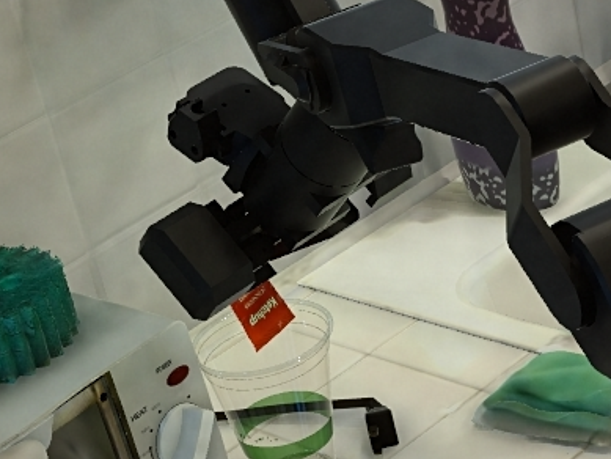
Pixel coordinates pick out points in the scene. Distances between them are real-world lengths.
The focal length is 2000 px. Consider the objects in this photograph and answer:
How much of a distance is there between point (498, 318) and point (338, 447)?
0.18 meters

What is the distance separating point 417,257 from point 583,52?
1.060ft

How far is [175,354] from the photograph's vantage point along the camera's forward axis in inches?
44.37

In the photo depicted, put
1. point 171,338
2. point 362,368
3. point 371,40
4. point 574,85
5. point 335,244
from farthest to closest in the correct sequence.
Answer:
point 335,244
point 362,368
point 171,338
point 371,40
point 574,85

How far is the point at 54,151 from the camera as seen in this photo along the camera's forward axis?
141.0 cm

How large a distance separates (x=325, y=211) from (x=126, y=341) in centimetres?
14.2

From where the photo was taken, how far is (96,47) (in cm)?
142.0

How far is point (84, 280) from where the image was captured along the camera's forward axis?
57.04 inches

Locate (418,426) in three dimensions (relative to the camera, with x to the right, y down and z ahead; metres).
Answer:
(0.077, 0.134, 1.356)

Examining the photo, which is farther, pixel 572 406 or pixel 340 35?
pixel 572 406

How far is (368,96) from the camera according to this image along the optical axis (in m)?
1.02

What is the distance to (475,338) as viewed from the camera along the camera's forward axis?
1.45 meters

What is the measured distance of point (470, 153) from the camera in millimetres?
1613

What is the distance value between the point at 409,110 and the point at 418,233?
2.073 ft

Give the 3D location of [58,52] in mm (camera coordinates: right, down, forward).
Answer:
(-173, -124, 1398)

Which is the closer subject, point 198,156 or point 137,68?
point 198,156

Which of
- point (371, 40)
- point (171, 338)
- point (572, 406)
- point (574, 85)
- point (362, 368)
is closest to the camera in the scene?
point (574, 85)

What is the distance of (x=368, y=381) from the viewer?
1.43 metres

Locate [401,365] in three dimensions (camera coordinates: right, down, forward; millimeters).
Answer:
(69, 98, 1437)

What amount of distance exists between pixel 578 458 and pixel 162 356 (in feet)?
1.02

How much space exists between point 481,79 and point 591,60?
0.92 metres

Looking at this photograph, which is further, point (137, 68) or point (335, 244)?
point (335, 244)

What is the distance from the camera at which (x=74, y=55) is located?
1.41 meters
